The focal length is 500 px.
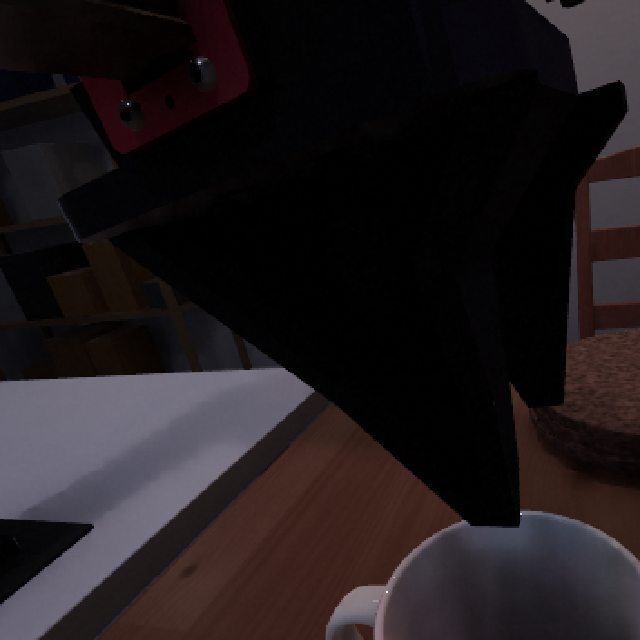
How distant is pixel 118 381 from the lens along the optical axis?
0.66m

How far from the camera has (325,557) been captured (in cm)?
28.1

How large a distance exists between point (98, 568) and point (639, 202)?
194.6 cm

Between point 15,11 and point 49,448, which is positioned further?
point 49,448

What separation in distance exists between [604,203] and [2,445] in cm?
186.2

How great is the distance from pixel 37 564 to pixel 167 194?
339mm

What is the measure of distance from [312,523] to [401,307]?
27.2 centimetres

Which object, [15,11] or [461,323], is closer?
[15,11]

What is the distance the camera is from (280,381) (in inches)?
20.92

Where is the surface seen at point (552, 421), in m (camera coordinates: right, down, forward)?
(0.166, 0.073, 0.314)

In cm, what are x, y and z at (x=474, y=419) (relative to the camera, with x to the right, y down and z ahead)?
(2.6, 1.6, 7.5)

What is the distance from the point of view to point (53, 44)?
0.04m

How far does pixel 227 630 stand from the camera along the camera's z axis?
0.830 feet

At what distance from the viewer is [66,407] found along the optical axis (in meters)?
0.61

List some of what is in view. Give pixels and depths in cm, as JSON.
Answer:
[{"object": "dark red coffee cup", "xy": [450, 608], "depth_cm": 16.2}]

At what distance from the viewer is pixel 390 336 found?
84 millimetres

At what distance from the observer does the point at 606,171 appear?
880 millimetres
